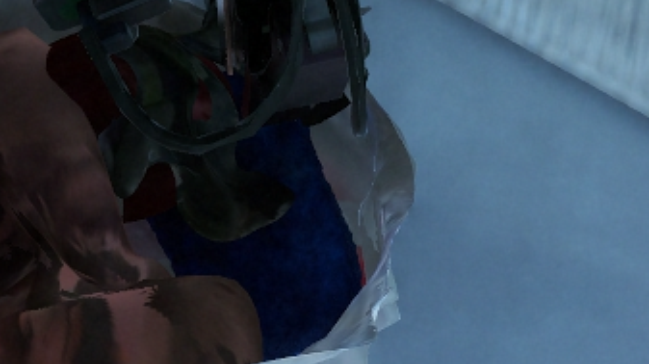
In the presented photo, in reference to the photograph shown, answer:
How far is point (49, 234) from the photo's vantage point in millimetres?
1591

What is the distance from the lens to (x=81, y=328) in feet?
5.186

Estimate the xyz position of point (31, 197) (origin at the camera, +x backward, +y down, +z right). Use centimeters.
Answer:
(-159.9, 0.5, -9.7)

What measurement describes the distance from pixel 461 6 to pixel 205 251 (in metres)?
0.142

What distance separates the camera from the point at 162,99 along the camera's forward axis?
63.95 inches

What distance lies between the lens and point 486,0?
1.718 metres

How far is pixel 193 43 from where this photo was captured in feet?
5.378

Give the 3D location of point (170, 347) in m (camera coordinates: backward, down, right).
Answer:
(-1.581, 0.054, -0.051)

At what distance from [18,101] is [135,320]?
0.097m

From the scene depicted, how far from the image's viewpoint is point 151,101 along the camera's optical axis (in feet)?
5.326

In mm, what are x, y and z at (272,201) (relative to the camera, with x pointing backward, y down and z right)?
(-1613, 6, -17)

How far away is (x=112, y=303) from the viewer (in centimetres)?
157.7

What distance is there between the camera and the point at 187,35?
5.391 feet

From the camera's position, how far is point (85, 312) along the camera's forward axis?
157.9cm
